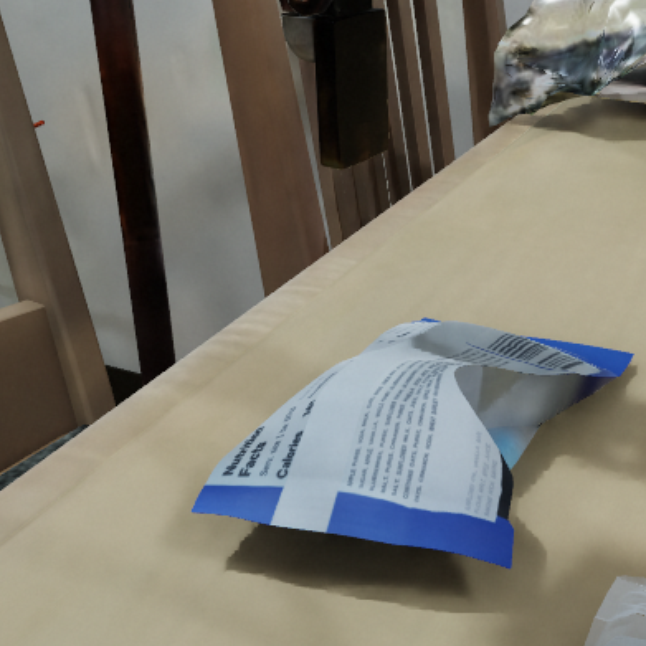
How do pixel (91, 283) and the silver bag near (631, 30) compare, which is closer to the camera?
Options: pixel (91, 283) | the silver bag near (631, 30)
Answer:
the silver bag near (631, 30)
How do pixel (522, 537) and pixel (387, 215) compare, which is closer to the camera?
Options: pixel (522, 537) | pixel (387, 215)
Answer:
pixel (522, 537)
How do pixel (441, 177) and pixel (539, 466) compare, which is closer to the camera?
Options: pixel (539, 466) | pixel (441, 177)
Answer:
pixel (539, 466)
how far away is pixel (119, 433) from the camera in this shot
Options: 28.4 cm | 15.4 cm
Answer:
28.4 cm
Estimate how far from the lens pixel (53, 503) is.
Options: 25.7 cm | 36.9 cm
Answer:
25.7 cm
